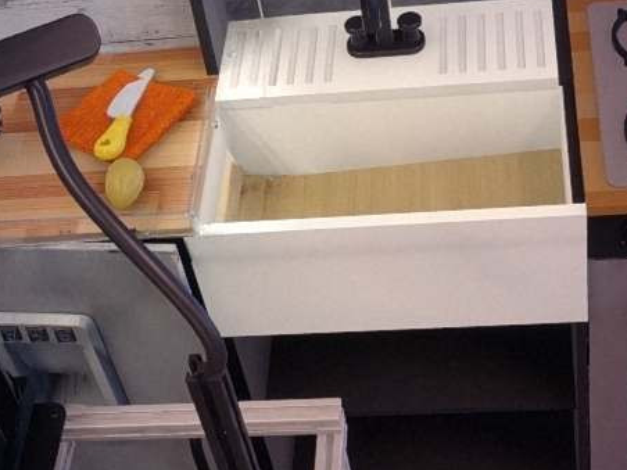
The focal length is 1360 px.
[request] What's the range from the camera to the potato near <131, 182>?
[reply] approximately 1.17 m
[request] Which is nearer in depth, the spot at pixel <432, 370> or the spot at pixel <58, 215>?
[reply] the spot at pixel <58, 215>
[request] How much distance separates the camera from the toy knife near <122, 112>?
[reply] approximately 1.25 m
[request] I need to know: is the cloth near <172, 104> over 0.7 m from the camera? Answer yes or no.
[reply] yes
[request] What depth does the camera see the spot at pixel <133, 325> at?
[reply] approximately 1.24 m
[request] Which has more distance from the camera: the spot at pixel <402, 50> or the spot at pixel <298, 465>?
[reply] the spot at pixel <298, 465>
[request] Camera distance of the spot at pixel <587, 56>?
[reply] approximately 1.23 m
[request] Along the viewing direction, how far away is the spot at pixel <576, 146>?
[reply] approximately 1.17 m
